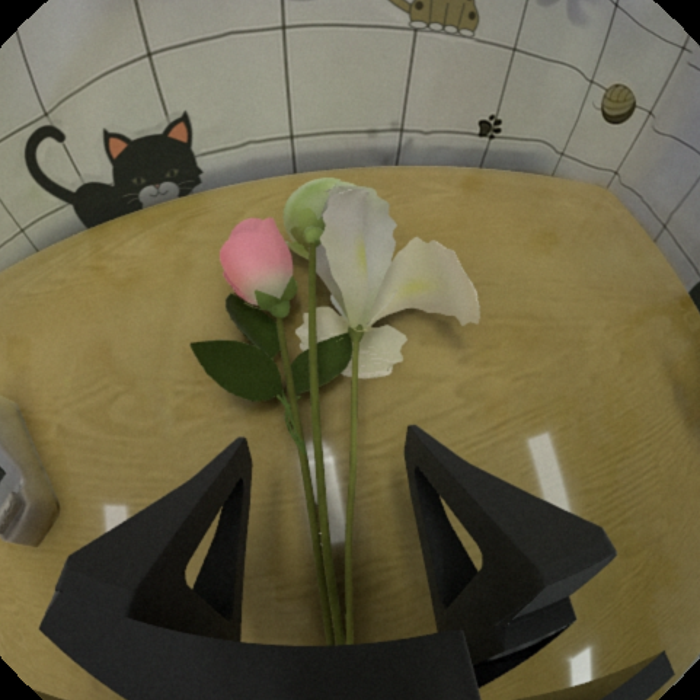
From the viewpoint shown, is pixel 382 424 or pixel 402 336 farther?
pixel 402 336

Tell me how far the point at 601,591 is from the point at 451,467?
195 mm

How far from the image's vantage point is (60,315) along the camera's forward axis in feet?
0.659

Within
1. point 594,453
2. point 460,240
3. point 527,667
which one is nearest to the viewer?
point 527,667

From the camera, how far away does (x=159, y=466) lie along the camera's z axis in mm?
155

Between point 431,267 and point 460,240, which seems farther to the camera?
point 460,240

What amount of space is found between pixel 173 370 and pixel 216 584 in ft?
0.472

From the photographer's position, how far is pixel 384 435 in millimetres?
171

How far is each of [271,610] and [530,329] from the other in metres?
0.244

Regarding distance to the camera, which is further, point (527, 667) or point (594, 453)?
point (594, 453)

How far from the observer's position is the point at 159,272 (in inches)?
8.74

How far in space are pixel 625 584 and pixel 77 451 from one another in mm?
385

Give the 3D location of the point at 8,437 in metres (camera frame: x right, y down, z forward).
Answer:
(-0.235, 0.059, 0.123)

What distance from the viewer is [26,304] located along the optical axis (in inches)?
8.10

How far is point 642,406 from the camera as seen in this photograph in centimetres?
18.2

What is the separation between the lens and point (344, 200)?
0.537 feet

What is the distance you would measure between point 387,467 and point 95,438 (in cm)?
18.7

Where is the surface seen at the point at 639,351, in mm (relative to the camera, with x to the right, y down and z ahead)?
(264, 1, 207)

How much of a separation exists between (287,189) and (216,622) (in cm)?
31.2

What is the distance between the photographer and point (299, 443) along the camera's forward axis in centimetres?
15.2

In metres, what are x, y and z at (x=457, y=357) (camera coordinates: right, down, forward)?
(0.069, 0.005, 0.196)

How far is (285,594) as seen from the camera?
0.128 meters

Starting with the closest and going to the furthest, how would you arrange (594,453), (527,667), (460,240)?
1. (527,667)
2. (594,453)
3. (460,240)
